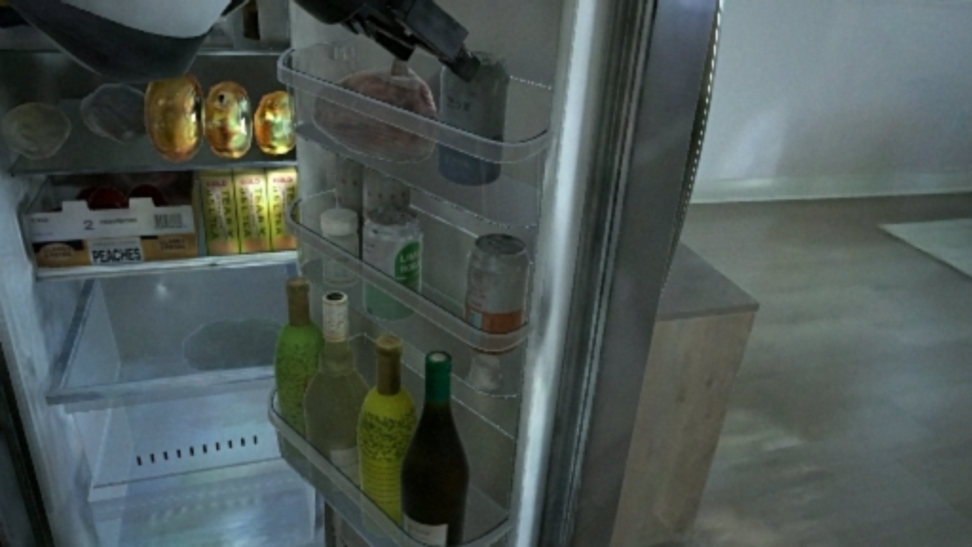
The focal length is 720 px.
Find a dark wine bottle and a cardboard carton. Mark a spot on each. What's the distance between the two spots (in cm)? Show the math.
Dark wine bottle: pixel (439, 523), depth ≈ 78.4 cm
Cardboard carton: pixel (147, 204), depth ≈ 116.0 cm
Offset in the image plane ≈ 62.2 cm
Depth offset = 116.0 − 78.4 = 37.6 cm
Total distance = √(offset in the image plane² + depth offset²) = √(62.2² + 37.6²) = 72.7 cm
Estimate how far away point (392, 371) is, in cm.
78.9
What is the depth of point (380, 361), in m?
0.79
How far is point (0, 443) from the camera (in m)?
1.04
